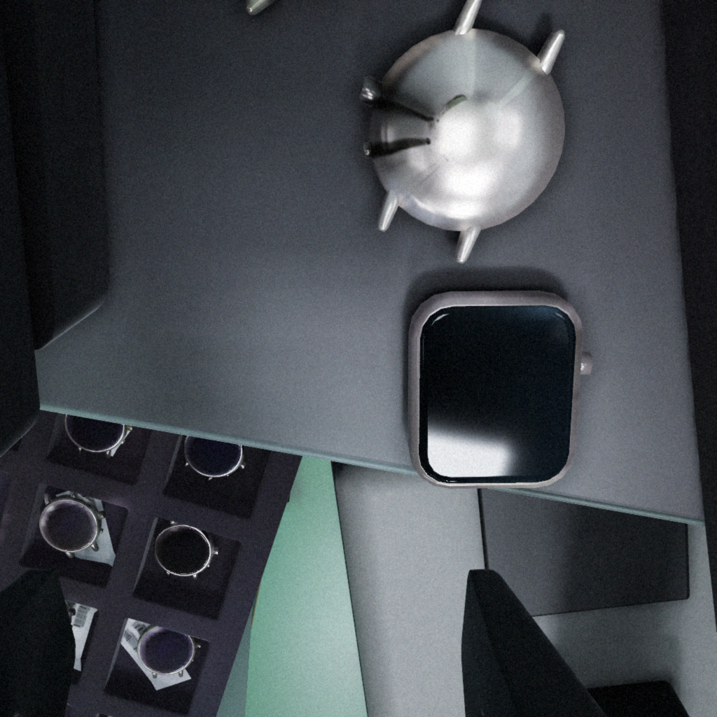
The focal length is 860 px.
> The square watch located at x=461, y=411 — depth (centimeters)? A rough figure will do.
19 cm.
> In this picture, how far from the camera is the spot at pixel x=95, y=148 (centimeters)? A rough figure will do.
18 cm.
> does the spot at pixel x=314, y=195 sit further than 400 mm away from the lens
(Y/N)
N.
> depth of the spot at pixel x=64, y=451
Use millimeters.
558 mm.
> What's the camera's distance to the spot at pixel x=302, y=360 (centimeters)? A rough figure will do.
19 cm.
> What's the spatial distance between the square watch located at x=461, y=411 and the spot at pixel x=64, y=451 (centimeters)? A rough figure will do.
43 cm.
